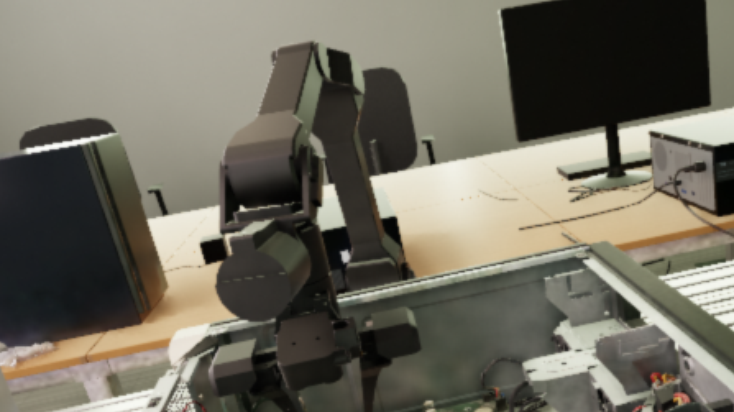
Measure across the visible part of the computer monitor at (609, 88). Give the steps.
True span ≈ 54.3 cm
Edges: (510, 102), (709, 74)
Span in the image = √((709 - 510)² + (102 - 74)²) = 201 px
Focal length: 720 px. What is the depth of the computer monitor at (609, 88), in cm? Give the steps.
Depth = focal length · true span / span in the image = 720 · 54.3 / 201 = 194.5 cm
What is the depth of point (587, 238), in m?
1.526
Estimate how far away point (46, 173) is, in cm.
134.3
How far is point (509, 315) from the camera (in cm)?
78.4
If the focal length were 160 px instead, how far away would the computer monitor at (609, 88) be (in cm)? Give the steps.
Depth = focal length · true span / span in the image = 160 · 54.3 / 201 = 43.2 cm
